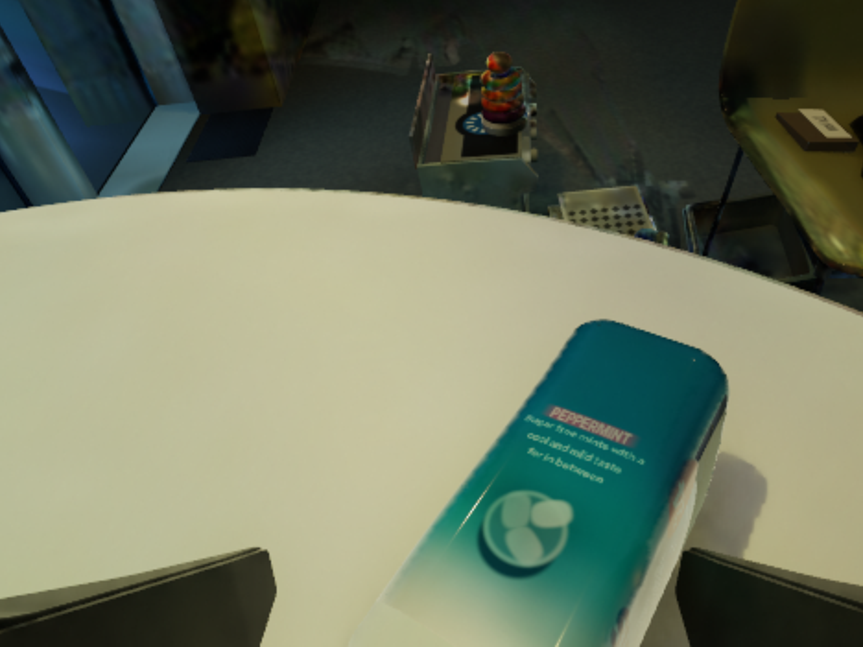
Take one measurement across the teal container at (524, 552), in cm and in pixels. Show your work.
True size ≈ 4.8 cm
Opposite edges: (476, 462), (661, 595)
Size in pixels = sqrt((661 - 476)^2 + (595 - 462)^2) = 228 px
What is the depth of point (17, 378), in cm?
25.0
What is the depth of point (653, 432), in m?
0.134
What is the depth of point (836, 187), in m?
0.874
